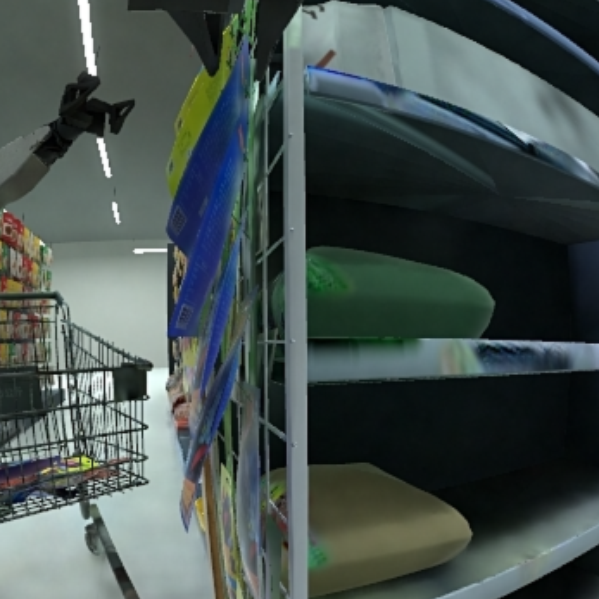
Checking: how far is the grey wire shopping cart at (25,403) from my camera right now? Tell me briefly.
About 974 mm from the camera.
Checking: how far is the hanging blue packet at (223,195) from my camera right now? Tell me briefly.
About 270 mm from the camera.
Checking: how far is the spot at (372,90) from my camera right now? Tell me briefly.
About 372 mm from the camera.
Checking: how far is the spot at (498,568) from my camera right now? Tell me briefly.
About 433 mm from the camera.
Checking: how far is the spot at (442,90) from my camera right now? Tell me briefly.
About 421 mm from the camera.
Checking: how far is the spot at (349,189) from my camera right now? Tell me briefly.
About 683 mm from the camera.
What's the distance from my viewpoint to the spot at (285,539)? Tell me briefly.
The camera is 376 mm from the spot at (285,539).
